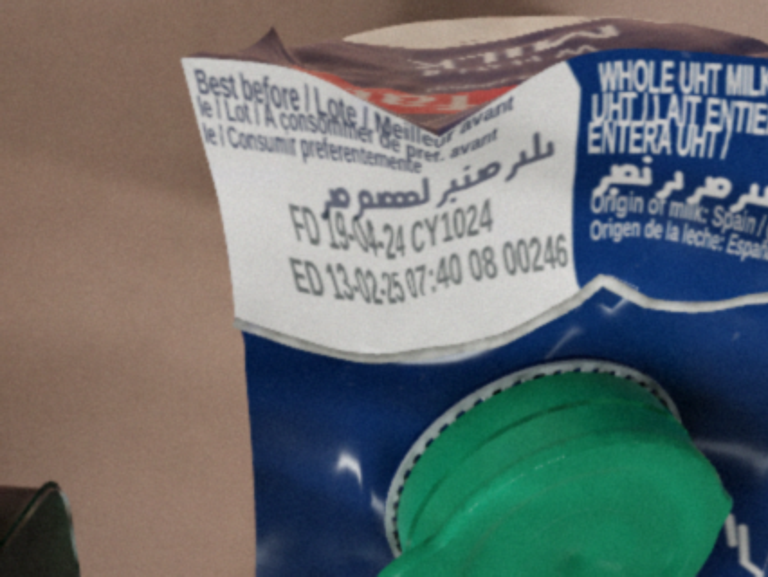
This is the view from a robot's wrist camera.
* **the surface at (186, 228) left/right from fingers (mm; count left as positive):** 101
* **left-right and up-down from the gripper's centerline to the surface at (296, 36) (mm; count left and up as positive):** 59, 33
* **the surface at (296, 36) forward offset from the jaw tips along the gripper's axis (mm):** 195
